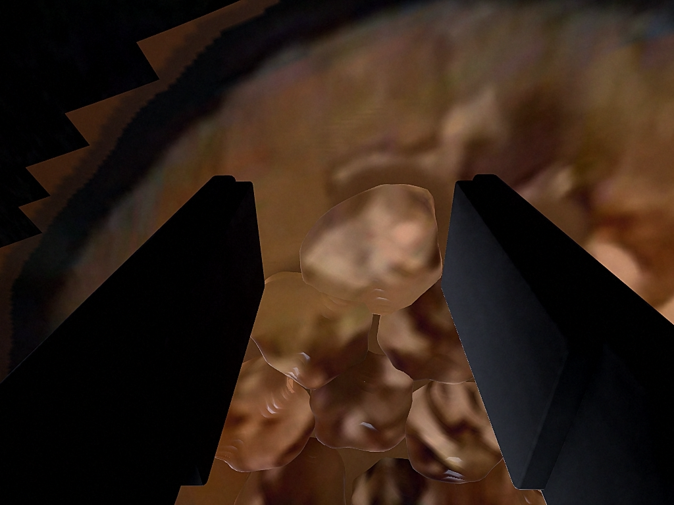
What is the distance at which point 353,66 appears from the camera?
0.080m

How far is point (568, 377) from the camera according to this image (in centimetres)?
3.6

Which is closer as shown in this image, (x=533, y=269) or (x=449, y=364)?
(x=533, y=269)

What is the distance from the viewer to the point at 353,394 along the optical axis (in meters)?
0.103

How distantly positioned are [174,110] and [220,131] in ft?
0.035

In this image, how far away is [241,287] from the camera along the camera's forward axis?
6.2cm

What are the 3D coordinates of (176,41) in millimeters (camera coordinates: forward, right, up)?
(79, -31, 41)

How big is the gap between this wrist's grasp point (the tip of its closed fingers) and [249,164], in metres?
0.026

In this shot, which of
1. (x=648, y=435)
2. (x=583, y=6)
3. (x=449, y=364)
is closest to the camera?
(x=648, y=435)

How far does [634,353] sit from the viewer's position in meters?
0.032

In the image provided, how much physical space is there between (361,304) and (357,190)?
27 mm

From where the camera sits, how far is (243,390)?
3.97 inches

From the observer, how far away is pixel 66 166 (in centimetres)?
8.7

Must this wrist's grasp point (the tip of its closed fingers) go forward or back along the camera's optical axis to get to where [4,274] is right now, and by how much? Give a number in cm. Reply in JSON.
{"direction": "forward", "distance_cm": 1.7}

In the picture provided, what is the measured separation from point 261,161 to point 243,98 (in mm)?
14

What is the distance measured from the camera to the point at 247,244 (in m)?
0.067

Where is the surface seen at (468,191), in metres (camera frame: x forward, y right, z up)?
(0.065, 0.021, 0.010)

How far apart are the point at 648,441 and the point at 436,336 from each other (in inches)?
2.67

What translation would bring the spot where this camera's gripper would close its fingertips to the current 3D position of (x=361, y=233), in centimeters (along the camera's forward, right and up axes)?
(1.2, 0.2, 0.1)

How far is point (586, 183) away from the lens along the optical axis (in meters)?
0.091

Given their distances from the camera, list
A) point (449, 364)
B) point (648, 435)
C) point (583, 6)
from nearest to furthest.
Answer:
point (648, 435), point (583, 6), point (449, 364)

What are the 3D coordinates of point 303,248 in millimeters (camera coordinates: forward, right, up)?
(91, -7, 1)

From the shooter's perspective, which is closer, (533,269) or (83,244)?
(533,269)

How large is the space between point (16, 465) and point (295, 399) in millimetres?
84

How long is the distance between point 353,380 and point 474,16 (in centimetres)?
8.4

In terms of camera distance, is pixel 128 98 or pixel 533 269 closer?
pixel 533 269

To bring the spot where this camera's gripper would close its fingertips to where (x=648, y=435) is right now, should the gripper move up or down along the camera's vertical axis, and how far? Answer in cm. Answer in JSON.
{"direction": "down", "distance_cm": 1.6}
